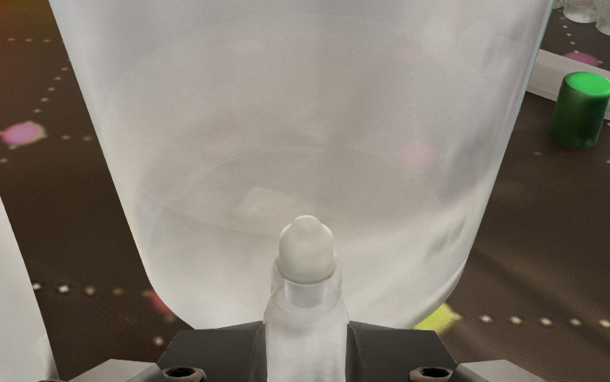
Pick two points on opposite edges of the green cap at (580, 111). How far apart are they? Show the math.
Actual size ≈ 2.6 cm
Edge pixels: (571, 147), (590, 72)
Size in pixels = √((590 - 571)² + (147 - 72)²) = 77 px
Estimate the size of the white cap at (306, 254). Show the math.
Actual size ≈ 1.1 cm
Edge pixels: (306, 215), (306, 285)
Size in pixels = 285 - 215 = 70 px
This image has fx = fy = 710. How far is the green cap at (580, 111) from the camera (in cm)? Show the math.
Depth = focal length · actual size / size in pixels = 710 · 2.6 / 77 = 24.0 cm
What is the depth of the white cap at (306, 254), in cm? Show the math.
Depth = focal length · actual size / size in pixels = 710 · 1.1 / 70 = 11.2 cm
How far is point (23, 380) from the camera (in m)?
0.11
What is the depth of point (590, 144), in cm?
24.6
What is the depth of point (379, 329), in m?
0.11
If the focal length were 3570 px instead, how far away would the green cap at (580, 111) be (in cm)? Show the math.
Depth = focal length · actual size / size in pixels = 3570 · 2.6 / 77 = 120.5 cm
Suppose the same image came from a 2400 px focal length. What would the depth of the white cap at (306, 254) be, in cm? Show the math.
Depth = focal length · actual size / size in pixels = 2400 · 1.1 / 70 = 37.7 cm
